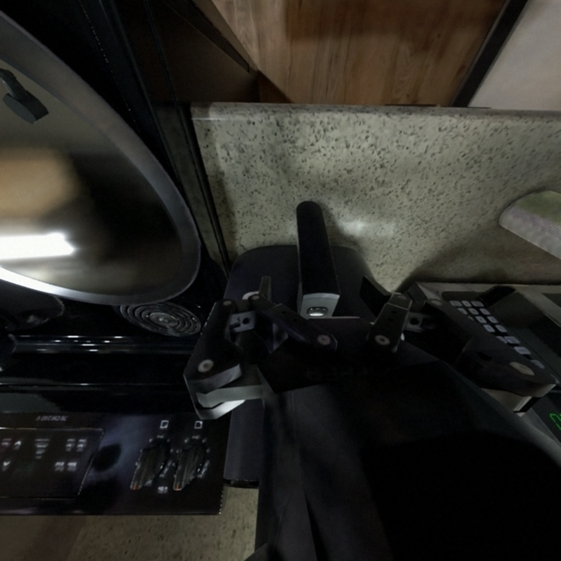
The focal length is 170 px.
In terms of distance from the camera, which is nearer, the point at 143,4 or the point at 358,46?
the point at 143,4

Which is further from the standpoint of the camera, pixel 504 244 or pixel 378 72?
pixel 378 72

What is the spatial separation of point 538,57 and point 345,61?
585 mm

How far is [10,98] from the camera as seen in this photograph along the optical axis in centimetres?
6.0

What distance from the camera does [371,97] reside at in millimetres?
747

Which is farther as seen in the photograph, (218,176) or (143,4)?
(218,176)

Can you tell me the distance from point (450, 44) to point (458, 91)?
0.17m

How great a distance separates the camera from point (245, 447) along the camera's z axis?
238 millimetres

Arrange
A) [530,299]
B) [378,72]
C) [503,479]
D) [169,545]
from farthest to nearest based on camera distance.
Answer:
[378,72] > [169,545] > [530,299] > [503,479]

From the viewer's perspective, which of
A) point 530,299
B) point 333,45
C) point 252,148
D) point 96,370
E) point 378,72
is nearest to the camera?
point 252,148

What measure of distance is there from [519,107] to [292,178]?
0.94m

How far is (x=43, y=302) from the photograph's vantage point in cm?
32.7

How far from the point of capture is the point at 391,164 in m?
0.20

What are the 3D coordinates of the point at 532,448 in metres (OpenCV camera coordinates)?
(0.045, 0.030, 0.030)

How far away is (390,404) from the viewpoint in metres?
0.04

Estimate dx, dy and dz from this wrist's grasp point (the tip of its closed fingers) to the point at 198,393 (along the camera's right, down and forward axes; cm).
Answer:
(-6.7, 4.5, -10.6)

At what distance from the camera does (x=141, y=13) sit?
114 mm

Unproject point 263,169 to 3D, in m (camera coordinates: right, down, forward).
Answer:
(-0.021, -0.138, 0.206)

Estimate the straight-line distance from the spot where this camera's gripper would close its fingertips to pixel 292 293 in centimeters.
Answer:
3.8

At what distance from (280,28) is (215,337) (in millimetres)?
1106

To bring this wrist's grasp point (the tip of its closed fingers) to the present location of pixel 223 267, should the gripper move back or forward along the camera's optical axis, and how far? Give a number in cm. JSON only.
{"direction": "forward", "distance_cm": 11.9}

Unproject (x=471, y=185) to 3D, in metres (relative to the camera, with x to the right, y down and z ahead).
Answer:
(0.252, -0.125, 0.219)

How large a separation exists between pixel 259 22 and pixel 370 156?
0.92 metres

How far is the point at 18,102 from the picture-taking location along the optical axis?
61 millimetres

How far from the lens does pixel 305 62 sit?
0.68 m

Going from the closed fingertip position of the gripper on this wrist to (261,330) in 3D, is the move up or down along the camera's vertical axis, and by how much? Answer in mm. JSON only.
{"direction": "down", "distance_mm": 36}

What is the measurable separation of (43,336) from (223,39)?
2.577 feet
